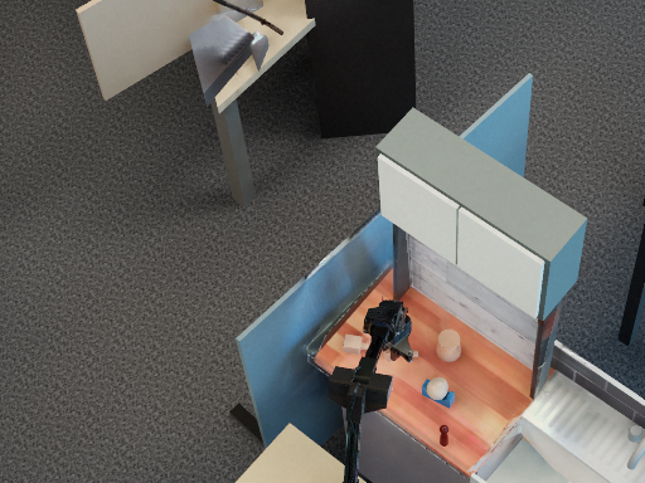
Operator: I'm wondering how far the beige container seen at 450,337 is from the beige wooden toy seen at 357,344. In cm, please. Answer in a sentence.
Robot: My estimate is 18 cm.
Operator: need distance the point at 231,141 to the point at 224,96
In cm, please. Answer in a sentence.
Robot: I get 19 cm.
Operator: Need depth of the beige container seen at 450,337 from the camera. In cm, please. Tell me briefly.
Robot: About 285 cm.
Operator: How distant is the point at 52,463 from the point at 112,159, in cm? Answer in a sentence.
Robot: I get 81 cm.
Operator: Between the point at 112,159 and the beige wooden toy seen at 357,344, which is at greater depth? Answer in a sentence.
Robot: The point at 112,159 is further away.
Operator: Estimate the distance from the camera to the point at 503,237. In cm, please. Answer in a sentence.
Robot: It's roughly 232 cm from the lens.
Operator: Distance of the point at 49,458 from the lens, in cm? Tell me briefly.
Robot: Maybe 341 cm.
